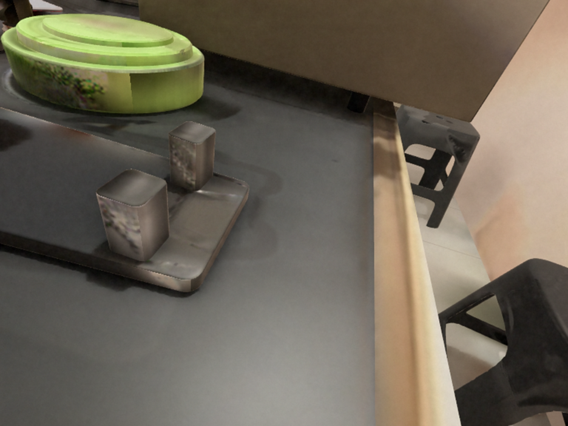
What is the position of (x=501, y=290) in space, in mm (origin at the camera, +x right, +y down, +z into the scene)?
(476, 169, 625)

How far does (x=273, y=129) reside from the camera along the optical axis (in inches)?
6.28

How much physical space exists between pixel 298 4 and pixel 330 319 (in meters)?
0.192

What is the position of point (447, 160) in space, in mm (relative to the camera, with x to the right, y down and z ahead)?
(878, -279, 1531)

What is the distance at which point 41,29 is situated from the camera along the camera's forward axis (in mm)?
130

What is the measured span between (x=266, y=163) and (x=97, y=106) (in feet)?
0.264

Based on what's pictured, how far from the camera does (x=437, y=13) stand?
17.3 cm

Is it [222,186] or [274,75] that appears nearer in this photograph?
[222,186]

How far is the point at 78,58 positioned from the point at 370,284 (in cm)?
14.8

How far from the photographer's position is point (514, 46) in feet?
0.579

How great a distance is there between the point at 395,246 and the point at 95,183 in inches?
3.97

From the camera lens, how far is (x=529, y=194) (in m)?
1.174

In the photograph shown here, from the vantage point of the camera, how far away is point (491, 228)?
1.336 metres

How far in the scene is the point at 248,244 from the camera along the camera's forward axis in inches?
3.51

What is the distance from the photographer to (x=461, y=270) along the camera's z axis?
124.5 centimetres

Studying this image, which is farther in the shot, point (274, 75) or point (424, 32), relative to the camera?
point (274, 75)

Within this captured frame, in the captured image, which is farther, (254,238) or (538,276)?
(538,276)
